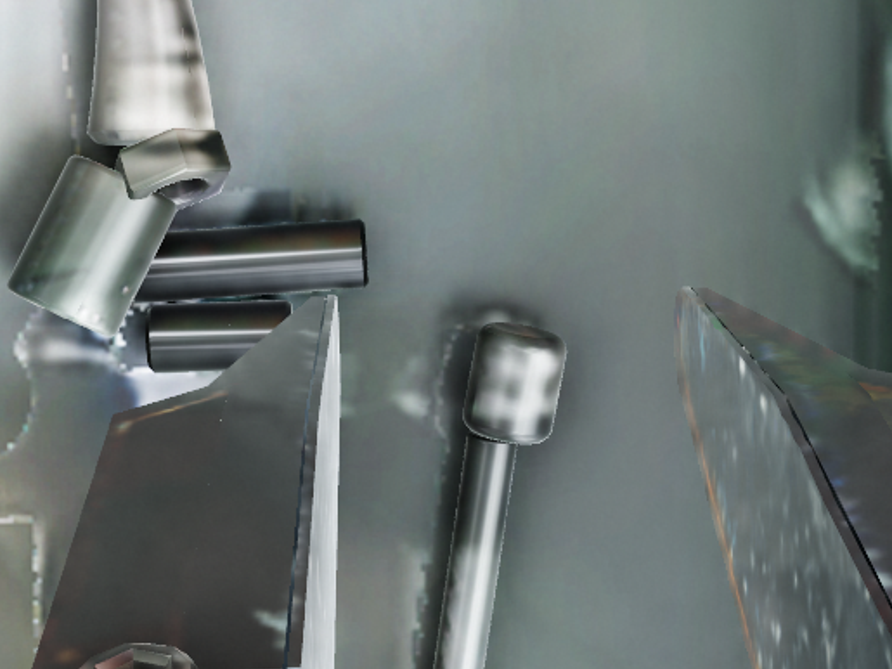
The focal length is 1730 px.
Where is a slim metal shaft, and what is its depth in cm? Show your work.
Position in the image: (272, 267)
Opposite edges: (149, 267), (367, 252)
Size in the image = sqrt((367 - 149)^2 + (267 - 252)^2) = 219 px
Physical size ≈ 2.8 cm
Distance = focal length * physical size / size in the image = 1730 * 2.8 / 219 = 22.1 cm
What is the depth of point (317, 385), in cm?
10.5
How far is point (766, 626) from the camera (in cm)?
10.4
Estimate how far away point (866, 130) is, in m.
0.230
